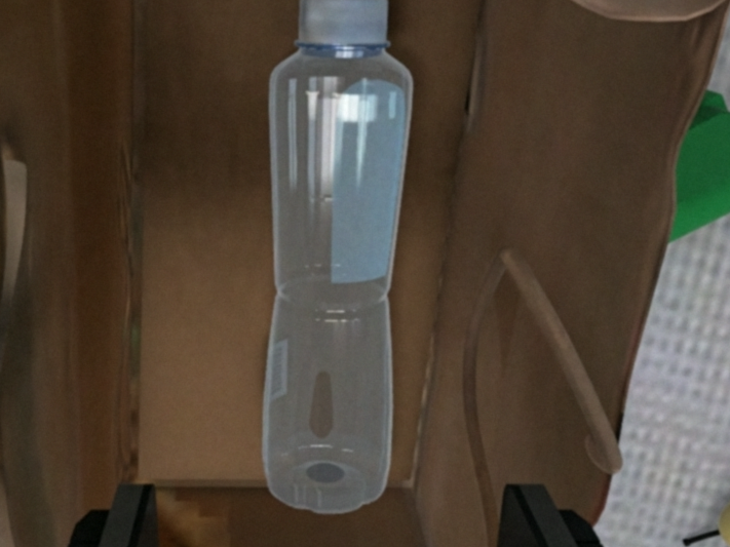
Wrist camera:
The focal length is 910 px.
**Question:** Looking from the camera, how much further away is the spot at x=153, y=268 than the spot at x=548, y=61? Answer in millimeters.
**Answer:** It's 119 millimeters farther away.

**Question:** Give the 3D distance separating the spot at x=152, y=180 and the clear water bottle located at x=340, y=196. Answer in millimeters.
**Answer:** They're about 105 millimeters apart.

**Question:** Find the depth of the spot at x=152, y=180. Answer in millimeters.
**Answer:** About 430 millimeters from the camera.

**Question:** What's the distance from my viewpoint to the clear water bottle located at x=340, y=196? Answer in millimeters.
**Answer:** It's about 380 millimeters away.

